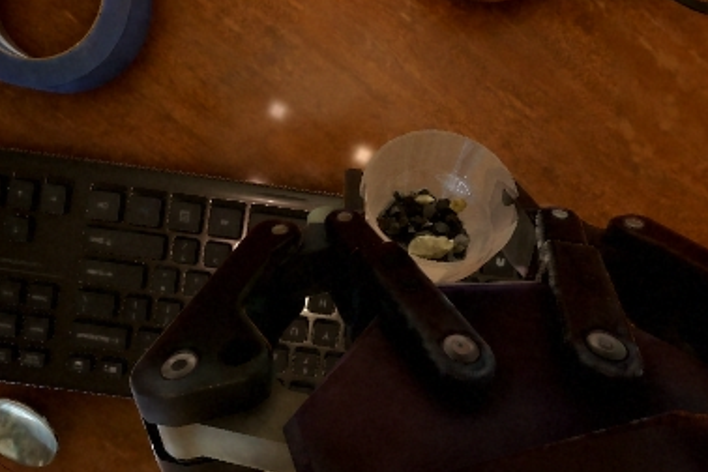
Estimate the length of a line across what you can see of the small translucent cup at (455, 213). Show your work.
True size ≈ 5.2 cm
Edge pixels: (385, 144), (496, 254)
Size in pixels = sqrt((496 - 385)^2 + (254 - 144)^2) = 156 px
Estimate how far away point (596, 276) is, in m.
0.090
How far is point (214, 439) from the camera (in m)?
0.074
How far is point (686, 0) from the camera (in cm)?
22.1
